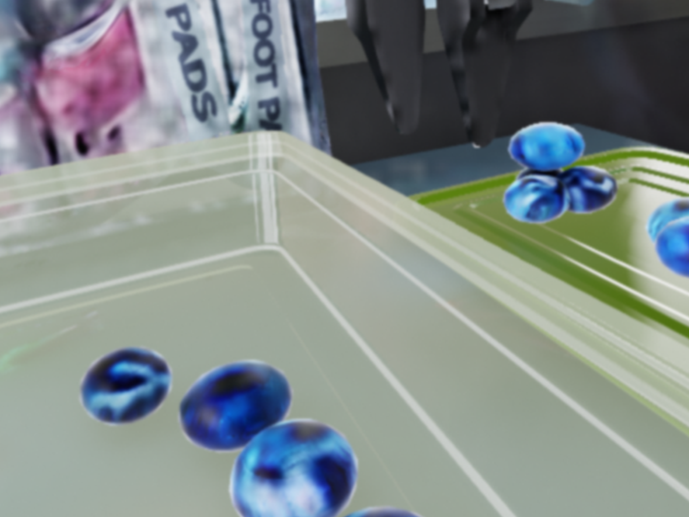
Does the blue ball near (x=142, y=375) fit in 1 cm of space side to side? No.
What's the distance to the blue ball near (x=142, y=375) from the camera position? ~19.0 cm.
